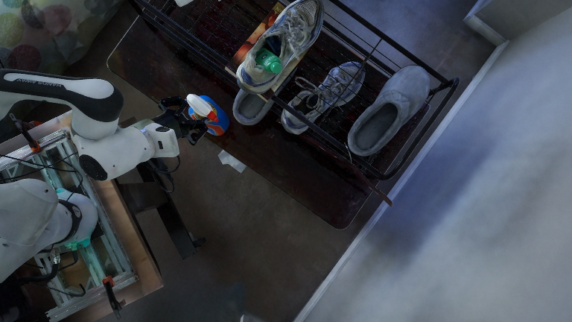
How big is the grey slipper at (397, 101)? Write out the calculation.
Real size ~ 25.9 cm
Endpoints: (356, 154), (424, 68)
Apparent size = sqrt((424 - 356)**2 + (154 - 68)**2) = 110 px
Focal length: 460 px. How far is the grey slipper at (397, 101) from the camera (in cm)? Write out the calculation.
Depth = focal length * real size / apparent size = 460 * 25.9 / 110 = 108.3 cm
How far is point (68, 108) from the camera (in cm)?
221.0
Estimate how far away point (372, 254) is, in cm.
188.3
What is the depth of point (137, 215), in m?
2.206
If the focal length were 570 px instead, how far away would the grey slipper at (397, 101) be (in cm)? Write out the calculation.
Depth = focal length * real size / apparent size = 570 * 25.9 / 110 = 134.2 cm
